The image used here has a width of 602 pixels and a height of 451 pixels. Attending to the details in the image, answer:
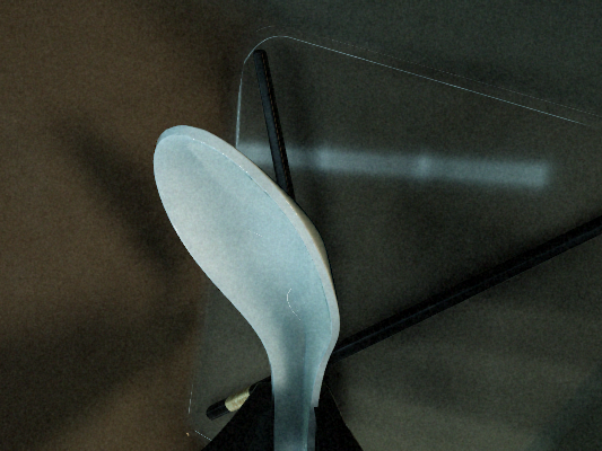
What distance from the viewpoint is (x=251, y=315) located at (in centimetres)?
10.1

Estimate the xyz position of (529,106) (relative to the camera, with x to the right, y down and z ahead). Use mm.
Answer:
(70, -36, 105)

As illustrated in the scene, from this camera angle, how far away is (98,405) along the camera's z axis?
0.150 metres

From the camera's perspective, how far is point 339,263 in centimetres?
14.7

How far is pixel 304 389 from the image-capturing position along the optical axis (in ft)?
0.353

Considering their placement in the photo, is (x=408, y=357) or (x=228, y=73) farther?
(x=408, y=357)

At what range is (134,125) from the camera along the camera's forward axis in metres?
0.108

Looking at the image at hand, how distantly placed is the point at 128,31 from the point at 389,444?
7.95 inches

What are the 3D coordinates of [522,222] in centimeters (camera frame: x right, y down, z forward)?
(7.6, -0.1, 11.7)

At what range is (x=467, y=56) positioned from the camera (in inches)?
3.80

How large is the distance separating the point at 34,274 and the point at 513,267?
15.0 centimetres

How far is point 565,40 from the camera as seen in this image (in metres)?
0.071

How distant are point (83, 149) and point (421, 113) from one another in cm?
10.3

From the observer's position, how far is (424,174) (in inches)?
4.83

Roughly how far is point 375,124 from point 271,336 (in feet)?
0.258

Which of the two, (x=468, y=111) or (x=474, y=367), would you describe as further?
(x=474, y=367)

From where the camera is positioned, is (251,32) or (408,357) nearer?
(251,32)
